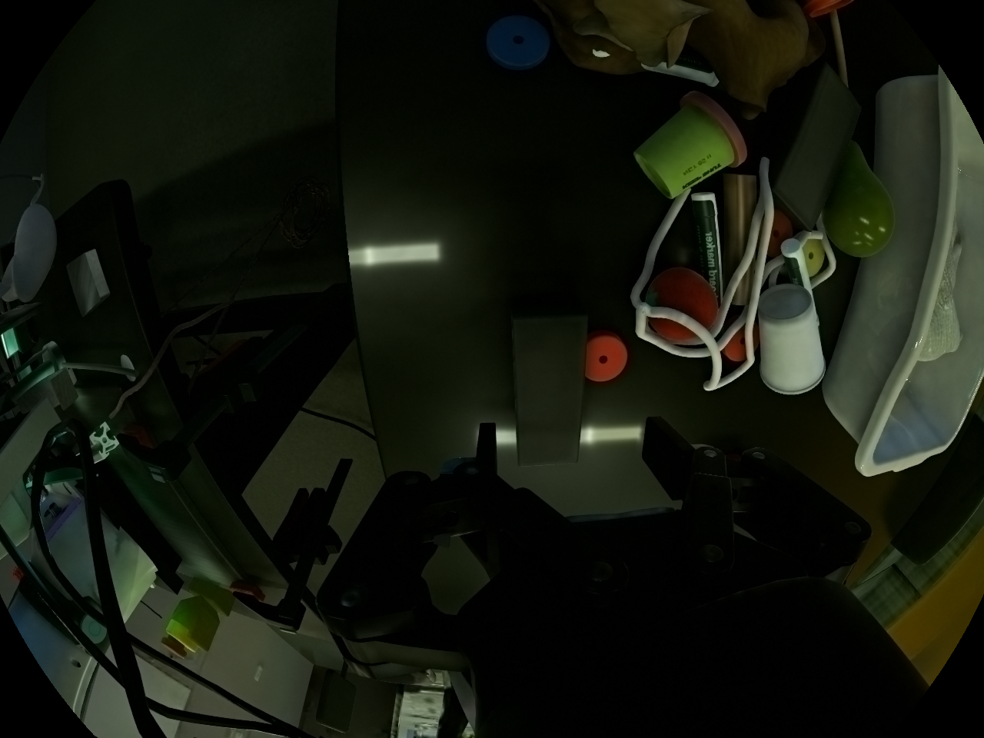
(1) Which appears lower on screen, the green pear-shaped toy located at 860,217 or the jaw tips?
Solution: the jaw tips
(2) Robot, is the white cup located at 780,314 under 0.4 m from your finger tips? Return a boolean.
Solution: true
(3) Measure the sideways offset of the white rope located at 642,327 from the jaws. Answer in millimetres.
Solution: 54 mm to the right
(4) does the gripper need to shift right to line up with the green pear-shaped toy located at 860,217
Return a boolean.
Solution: true
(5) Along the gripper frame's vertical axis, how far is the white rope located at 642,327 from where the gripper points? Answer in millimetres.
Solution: 41 mm up
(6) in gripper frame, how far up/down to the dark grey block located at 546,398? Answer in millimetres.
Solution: 12 mm down
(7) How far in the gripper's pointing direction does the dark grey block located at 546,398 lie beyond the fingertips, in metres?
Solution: 0.082 m
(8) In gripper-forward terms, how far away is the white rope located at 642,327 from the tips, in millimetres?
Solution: 60 mm
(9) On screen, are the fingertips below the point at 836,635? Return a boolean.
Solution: false
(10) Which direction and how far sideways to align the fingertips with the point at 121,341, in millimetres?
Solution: 310 mm to the left
